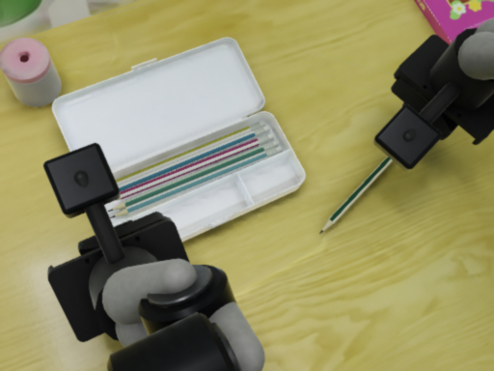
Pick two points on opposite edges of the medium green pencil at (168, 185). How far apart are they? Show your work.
Actual size ≈ 18.8 cm
Opposite edges: (108, 210), (278, 142)
Size in pixels = √((278 − 108)² + (210 − 142)²) = 183 px
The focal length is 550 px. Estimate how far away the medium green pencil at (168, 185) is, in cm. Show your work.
Depth = focal length × actual size / size in pixels = 550 × 18.8 / 183 = 56.5 cm
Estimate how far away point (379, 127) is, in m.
0.61
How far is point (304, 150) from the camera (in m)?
0.59
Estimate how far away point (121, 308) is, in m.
0.35
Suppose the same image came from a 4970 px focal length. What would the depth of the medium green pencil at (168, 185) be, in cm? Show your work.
Depth = focal length × actual size / size in pixels = 4970 × 18.8 / 183 = 510.6 cm
